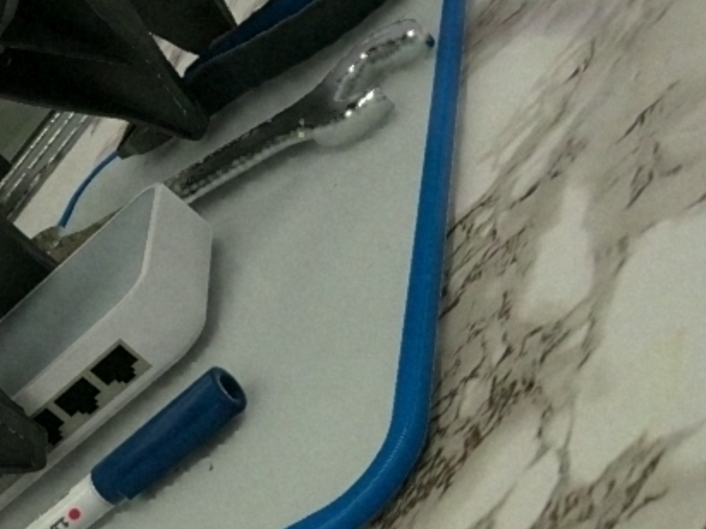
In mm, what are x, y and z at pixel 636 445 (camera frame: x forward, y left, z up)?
(226, -45, -28)

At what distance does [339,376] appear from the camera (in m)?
0.30

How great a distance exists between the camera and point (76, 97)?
1.611ft

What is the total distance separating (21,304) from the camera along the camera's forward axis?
428 millimetres

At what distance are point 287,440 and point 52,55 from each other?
9.32 inches

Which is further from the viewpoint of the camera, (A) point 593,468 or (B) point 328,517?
(B) point 328,517

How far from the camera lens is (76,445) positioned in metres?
0.38

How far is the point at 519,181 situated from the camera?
316 millimetres

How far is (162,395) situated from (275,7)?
0.604 ft

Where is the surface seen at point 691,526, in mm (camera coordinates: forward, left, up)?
(206, -48, -37)

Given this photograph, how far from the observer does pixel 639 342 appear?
24.4 centimetres

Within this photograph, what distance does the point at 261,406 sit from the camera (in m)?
0.32

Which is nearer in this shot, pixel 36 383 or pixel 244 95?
pixel 36 383

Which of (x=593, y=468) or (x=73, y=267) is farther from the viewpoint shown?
(x=73, y=267)

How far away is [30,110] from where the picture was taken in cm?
81.9

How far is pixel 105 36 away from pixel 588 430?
11.38 inches

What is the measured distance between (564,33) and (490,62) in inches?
1.05
